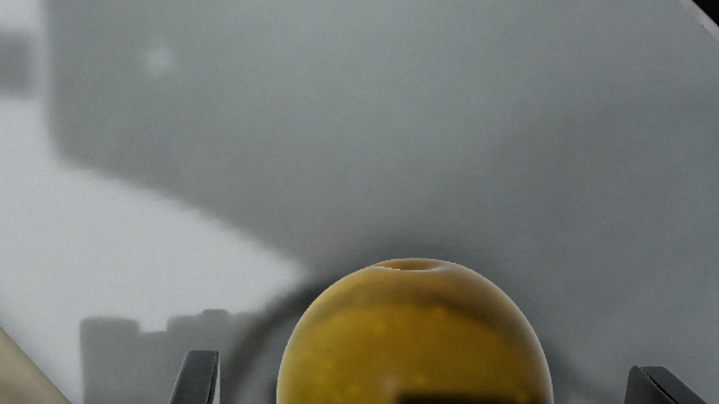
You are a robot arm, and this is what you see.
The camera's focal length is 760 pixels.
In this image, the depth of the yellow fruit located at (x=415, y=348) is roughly 0.136 meters.
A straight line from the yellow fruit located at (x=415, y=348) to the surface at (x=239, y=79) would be 0.075 meters long.
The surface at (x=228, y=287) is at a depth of 0.183 meters.
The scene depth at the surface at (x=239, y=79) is 0.172 meters.
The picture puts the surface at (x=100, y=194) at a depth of 0.175 meters.
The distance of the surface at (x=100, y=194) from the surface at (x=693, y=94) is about 0.139 meters.
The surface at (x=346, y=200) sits 0.181 meters from the camera.
